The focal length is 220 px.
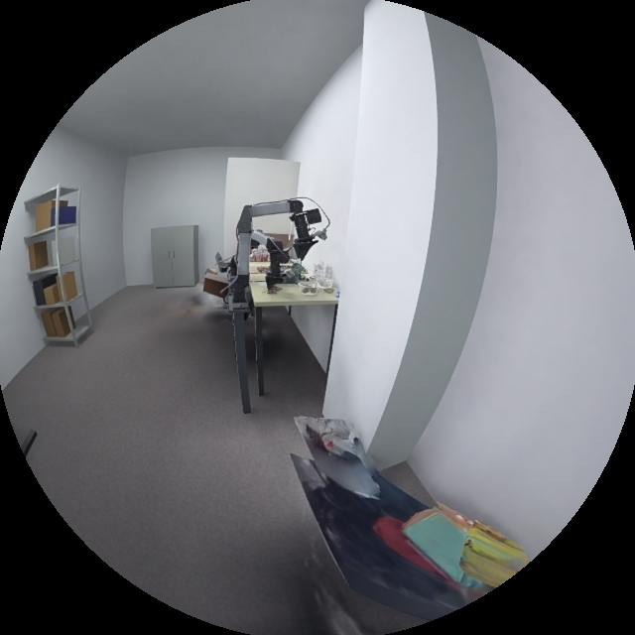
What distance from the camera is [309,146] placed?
2030mm

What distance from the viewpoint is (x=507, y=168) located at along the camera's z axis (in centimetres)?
45.9

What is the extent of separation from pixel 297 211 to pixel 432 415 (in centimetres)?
114.4

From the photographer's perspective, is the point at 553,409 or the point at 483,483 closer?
the point at 553,409

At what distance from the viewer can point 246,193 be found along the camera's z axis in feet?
7.66

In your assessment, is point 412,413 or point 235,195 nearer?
point 412,413

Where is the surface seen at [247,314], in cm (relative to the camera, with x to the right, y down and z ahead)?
(-59.1, -2.9, 182.8)

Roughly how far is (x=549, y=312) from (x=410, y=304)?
18.80 inches

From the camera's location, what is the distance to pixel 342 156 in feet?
4.40

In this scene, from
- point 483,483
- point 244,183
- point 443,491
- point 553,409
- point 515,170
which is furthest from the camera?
point 244,183

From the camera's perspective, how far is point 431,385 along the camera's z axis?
78.8 centimetres

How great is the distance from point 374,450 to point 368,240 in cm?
91.0

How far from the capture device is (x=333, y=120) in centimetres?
140.3

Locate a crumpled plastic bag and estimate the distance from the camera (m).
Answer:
(355, 471), 0.753 m

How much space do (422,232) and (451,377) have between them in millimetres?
637

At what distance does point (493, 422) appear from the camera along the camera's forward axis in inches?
23.21

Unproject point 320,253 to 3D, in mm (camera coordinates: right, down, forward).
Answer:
(30, -545, 1851)

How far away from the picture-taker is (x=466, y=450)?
68.2 cm
